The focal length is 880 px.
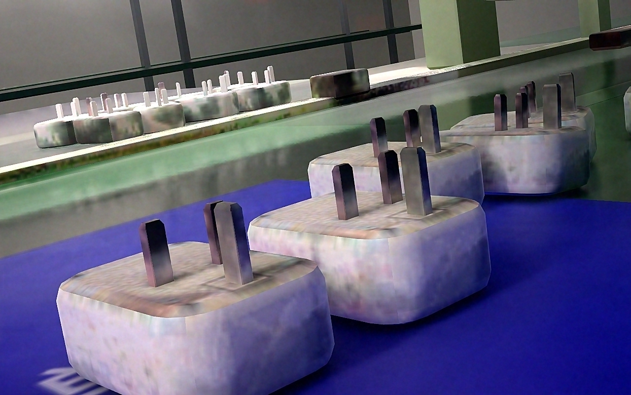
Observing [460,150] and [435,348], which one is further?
[460,150]

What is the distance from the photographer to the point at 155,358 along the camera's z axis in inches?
8.90

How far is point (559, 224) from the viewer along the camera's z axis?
0.372m

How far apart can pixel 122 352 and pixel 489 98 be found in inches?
31.48

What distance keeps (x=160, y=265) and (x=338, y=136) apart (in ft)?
2.012

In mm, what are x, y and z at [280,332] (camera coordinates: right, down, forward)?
(-9, 36, 234)

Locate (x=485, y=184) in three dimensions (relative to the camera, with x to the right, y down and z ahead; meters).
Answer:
(0.084, -0.006, 0.432)

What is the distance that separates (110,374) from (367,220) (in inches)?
3.72

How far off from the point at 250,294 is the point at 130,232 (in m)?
0.269

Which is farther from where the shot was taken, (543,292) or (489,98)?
(489,98)

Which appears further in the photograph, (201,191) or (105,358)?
(201,191)

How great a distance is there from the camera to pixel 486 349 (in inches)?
9.86

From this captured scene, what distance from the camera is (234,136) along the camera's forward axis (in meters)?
0.980

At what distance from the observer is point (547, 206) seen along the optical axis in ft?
1.329

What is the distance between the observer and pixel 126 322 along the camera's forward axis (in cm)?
23.4

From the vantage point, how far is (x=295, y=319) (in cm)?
23.8

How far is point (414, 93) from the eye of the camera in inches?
46.36
